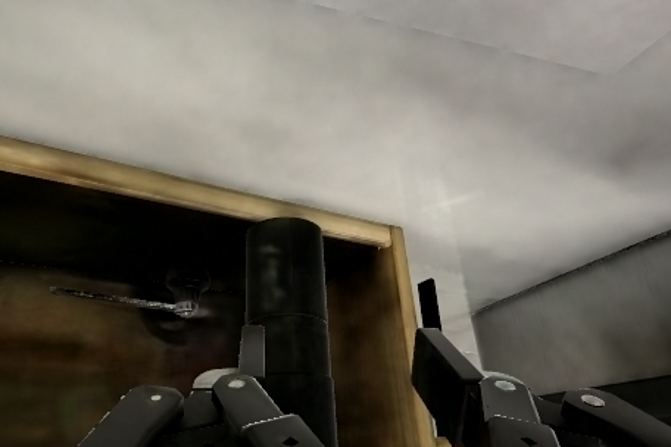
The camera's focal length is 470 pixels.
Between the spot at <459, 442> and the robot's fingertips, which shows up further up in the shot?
the robot's fingertips
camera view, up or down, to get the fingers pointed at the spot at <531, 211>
up
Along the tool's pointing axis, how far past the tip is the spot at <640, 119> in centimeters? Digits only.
2.6
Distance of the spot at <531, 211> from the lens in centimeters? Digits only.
24.0
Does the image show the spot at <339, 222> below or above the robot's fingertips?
above
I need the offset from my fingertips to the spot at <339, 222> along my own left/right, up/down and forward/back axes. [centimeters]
right by 1.4, up by 3.1, forward by 7.9
